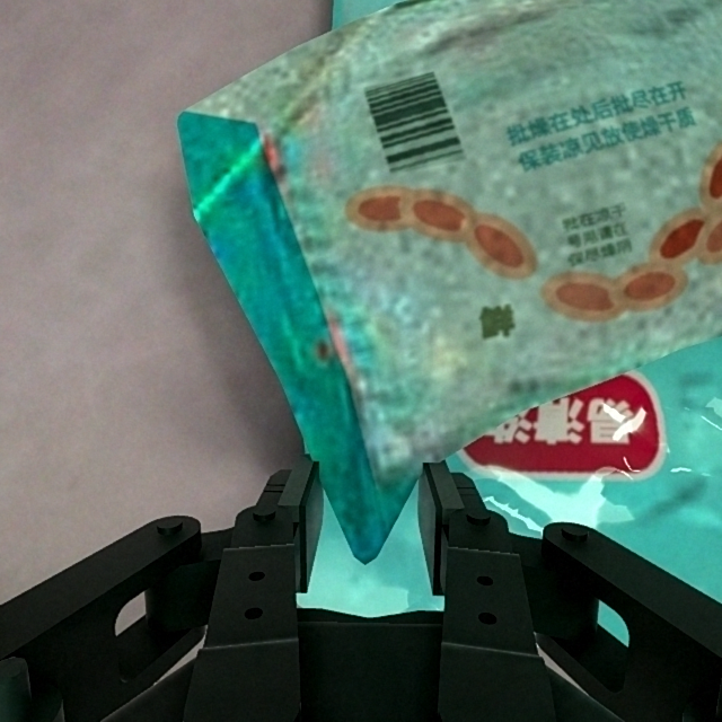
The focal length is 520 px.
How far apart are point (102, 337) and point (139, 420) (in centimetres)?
3.4

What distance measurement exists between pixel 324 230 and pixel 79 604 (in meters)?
0.11

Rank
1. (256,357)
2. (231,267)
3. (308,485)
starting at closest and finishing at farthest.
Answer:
(308,485)
(231,267)
(256,357)

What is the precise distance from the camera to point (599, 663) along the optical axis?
0.319 ft

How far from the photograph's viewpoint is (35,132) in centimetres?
20.6

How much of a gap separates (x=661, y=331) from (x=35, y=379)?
206mm

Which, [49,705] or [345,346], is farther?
[345,346]

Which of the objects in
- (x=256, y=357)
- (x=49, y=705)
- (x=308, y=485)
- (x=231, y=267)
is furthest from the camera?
(x=256, y=357)

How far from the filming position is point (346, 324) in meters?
0.15

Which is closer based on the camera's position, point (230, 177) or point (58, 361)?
point (230, 177)

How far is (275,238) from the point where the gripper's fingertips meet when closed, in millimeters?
80

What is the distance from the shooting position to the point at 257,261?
0.15 meters

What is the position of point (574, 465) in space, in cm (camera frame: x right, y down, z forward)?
(6.8, 3.3, 16.8)

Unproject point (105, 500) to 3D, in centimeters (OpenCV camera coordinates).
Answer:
(-8.9, 4.9, 18.4)

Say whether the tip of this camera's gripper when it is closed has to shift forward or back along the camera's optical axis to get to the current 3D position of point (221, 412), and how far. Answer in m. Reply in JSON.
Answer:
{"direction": "forward", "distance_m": 0.035}

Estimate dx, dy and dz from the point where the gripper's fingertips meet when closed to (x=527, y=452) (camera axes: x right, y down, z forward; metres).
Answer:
(0.051, -0.009, 0.019)

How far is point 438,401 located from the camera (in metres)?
0.15

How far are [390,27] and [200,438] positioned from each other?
148mm

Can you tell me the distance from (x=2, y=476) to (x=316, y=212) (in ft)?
0.48

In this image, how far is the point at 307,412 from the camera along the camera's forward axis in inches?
5.85

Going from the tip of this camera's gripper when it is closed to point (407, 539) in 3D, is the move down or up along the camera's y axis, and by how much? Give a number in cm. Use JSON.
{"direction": "down", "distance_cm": 1.9}

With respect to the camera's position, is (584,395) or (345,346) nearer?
(345,346)

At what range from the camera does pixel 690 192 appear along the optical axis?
13.7cm

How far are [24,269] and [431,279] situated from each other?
157 mm

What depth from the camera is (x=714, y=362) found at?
6.66 inches

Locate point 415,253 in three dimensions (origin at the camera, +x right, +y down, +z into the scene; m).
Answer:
(0.015, -0.029, 0.143)

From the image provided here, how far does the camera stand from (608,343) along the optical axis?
13.9cm
